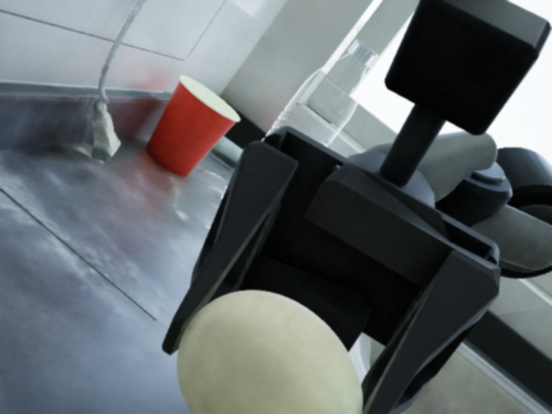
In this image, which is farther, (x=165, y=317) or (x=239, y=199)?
(x=165, y=317)

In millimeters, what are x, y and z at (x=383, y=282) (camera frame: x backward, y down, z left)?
(-243, 31, -45)

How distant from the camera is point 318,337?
0.155 meters

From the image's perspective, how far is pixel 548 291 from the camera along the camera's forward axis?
0.917 metres

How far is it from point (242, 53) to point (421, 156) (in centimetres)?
62.9

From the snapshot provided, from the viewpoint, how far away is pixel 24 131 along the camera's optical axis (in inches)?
16.54

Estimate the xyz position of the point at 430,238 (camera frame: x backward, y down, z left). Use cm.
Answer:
(-20.5, 1.1, -5.4)

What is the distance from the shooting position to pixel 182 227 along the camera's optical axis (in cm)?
50.8

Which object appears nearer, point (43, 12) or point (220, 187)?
point (43, 12)

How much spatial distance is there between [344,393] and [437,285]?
2.19 inches

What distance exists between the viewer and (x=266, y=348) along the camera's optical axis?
5.83 inches

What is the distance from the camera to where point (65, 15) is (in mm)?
391

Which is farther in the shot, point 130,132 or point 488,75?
point 130,132

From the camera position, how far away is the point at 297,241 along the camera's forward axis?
0.824ft

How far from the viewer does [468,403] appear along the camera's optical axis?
0.757 meters

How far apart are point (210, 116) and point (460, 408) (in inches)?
19.67

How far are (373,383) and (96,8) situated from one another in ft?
1.106
